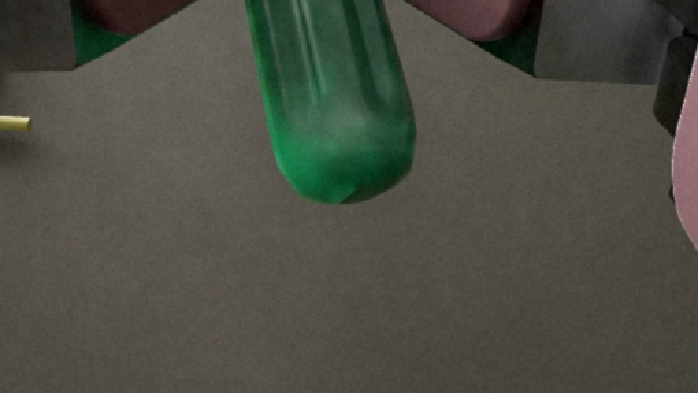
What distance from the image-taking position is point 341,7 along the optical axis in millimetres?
121

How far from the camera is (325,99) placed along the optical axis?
0.116 m

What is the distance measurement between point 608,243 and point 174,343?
88mm

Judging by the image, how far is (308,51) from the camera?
4.73 inches

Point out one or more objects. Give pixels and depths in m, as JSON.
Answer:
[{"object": "green screwdriver", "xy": [323, 29], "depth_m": 0.120}]

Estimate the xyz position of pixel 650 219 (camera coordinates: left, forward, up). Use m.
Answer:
(-0.061, 0.191, -0.004)

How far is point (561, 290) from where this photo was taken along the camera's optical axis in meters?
0.183

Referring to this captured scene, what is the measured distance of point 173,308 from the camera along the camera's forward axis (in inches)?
6.88

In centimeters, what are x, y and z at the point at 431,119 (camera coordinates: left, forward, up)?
(-1.8, 19.7, 1.7)

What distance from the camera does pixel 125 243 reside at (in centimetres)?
17.9

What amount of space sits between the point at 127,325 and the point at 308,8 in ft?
0.264

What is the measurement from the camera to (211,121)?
193 mm

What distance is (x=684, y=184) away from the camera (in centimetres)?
8.1

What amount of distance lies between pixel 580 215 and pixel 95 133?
102 mm

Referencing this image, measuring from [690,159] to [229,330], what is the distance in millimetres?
111
